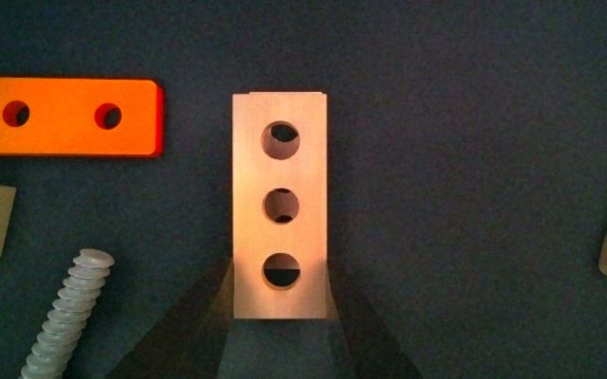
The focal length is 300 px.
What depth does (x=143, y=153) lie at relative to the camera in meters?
0.117

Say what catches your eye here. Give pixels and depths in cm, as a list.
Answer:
- wooden strip (45,133): 11.8 cm
- wooden block (306,117): 9.3 cm
- toy vise screw (43,367): 10.0 cm

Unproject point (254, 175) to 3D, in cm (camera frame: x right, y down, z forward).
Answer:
(-1.5, -0.4, 9.3)

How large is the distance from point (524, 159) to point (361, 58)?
0.080m

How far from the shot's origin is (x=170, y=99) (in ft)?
0.412

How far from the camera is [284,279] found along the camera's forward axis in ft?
0.394

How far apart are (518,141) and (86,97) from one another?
17.6 cm

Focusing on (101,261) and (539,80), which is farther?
(539,80)

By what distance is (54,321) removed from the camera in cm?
10.1

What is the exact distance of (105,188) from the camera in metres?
0.123

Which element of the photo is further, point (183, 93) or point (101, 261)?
point (183, 93)

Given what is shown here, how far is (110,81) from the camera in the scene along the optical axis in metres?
0.119

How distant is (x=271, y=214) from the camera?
11.6 centimetres

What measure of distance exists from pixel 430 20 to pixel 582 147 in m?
0.083

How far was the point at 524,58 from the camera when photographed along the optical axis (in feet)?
0.416

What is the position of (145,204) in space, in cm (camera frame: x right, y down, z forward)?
(-6.5, 0.6, 12.2)

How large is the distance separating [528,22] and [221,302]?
0.163 m

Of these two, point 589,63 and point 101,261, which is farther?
point 589,63
